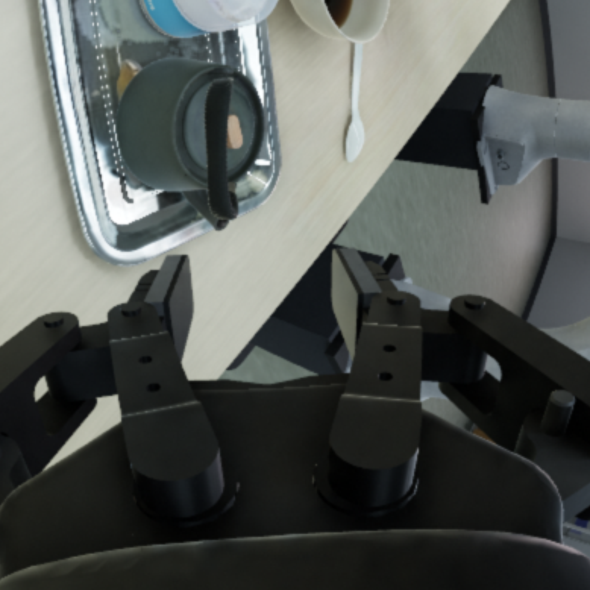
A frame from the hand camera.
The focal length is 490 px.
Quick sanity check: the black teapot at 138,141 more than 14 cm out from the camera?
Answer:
Yes
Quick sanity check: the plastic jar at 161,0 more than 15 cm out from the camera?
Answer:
Yes
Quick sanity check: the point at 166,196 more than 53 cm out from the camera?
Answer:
No
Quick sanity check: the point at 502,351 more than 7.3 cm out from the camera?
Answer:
Yes
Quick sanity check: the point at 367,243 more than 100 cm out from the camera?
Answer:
Yes
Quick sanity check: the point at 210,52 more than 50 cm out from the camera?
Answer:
No
